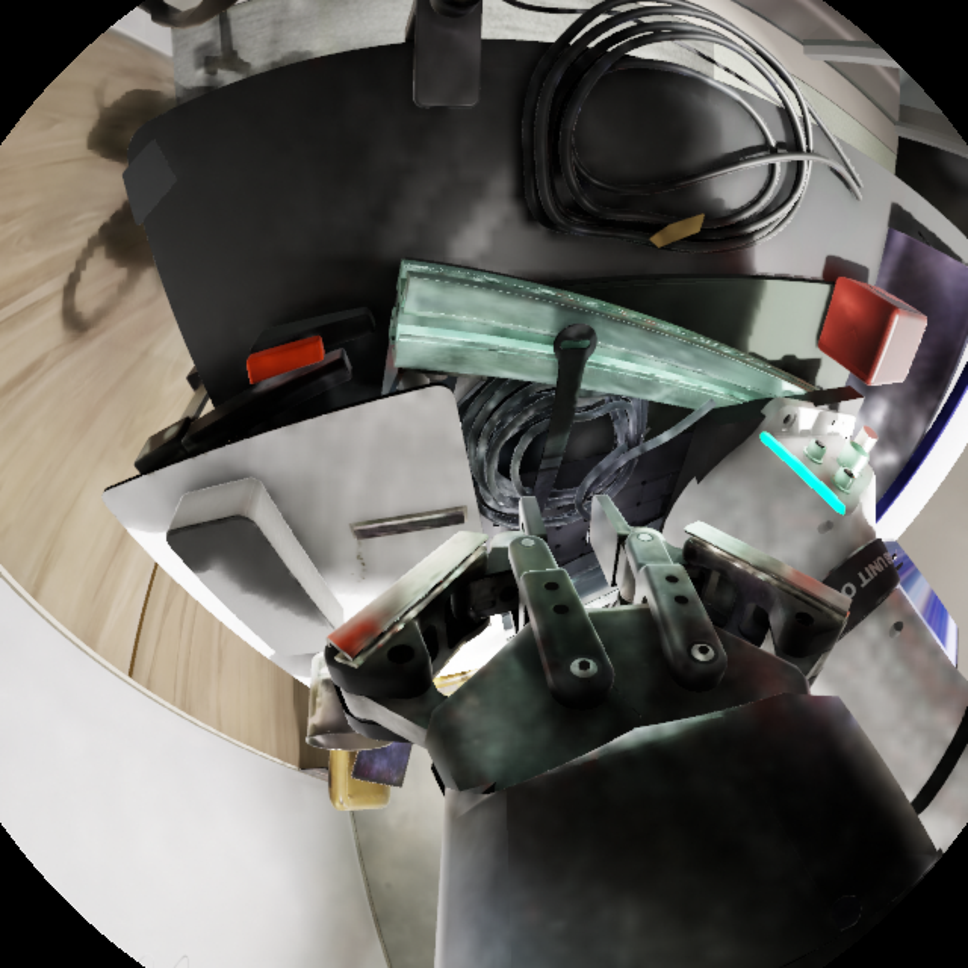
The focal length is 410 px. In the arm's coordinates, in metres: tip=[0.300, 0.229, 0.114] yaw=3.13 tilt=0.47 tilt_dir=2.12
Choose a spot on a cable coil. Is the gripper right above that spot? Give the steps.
Cable coil: pixel (554, 94)
Spot straight below the gripper: (515, 428)
Gap right in the image ≈ 0.030 m
Gap up in the image ≈ 0.171 m
Image right, in the arm's axes = (cos(yaw), sin(yaw)) = (cos(3.13), sin(3.13)) = (-1.000, 0.012)
Image up, in the arm's axes = (-sin(yaw), cos(yaw)) = (-0.012, -1.000)
Move = gap right · image right + gap up · image up = 0.030 · (-1.000, 0.012) + 0.171 · (-0.012, -1.000) = (-0.032, -0.171) m
New position = tip + move = (0.300, 0.229) + (-0.032, -0.171) = (0.268, 0.058) m
Distance to move = √((-0.032)² + (-0.171)²) = 0.174 m
Lined up (within 0.02 m)? 0.174 ≥ 0.02, so no
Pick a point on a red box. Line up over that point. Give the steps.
Red box: pixel (874, 325)
Spot straight below the gripper: (515, 428)
Gap right in the image ≈ 0.293 m
Gap up in the image ≈ 0.072 m
Image right, in the arm's axes = (cos(yaw), sin(yaw)) = (cos(3.13), sin(3.13)) = (-1.000, 0.012)
Image up, in the arm's axes = (-sin(yaw), cos(yaw)) = (-0.012, -1.000)
Move = gap right · image right + gap up · image up = 0.293 · (-1.000, 0.012) + 0.072 · (-0.012, -1.000) = (-0.294, -0.068) m
New position = tip + move = (0.300, 0.229) + (-0.294, -0.068) = (0.006, 0.161) m
Distance to move = √((-0.294)² + (-0.068)²) = 0.302 m
Lined up before moving (within 0.02 m)? 0.302 ≥ 0.02, so no
